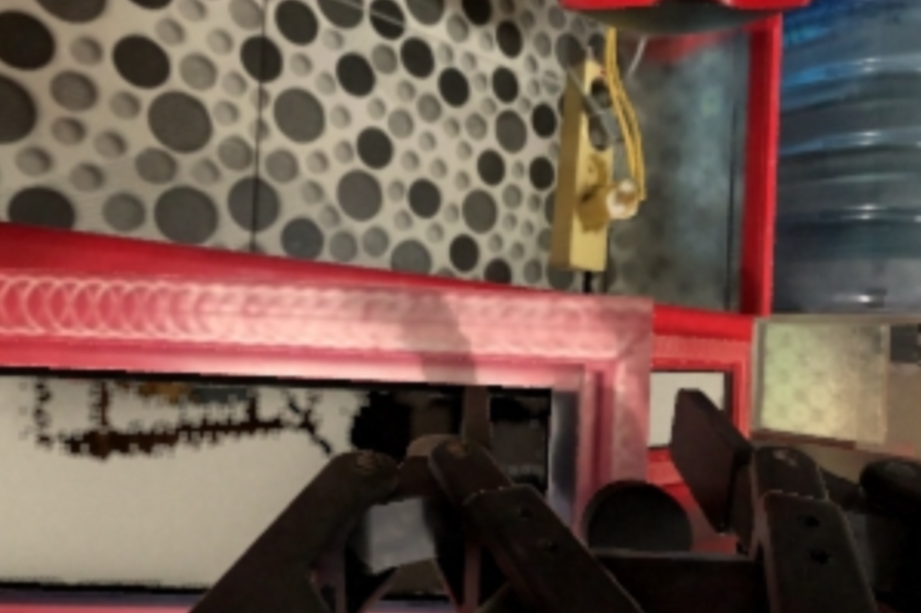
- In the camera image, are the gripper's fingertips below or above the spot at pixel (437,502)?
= above
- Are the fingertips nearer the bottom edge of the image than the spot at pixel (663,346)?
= yes
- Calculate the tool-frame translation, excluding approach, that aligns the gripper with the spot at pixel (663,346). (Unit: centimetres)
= right: 12.3 and down: 7.9
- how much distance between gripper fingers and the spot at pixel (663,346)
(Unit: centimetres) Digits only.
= 33.5
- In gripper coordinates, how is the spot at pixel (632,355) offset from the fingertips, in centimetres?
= right: 1.6, up: 1.6 and forward: 0.6
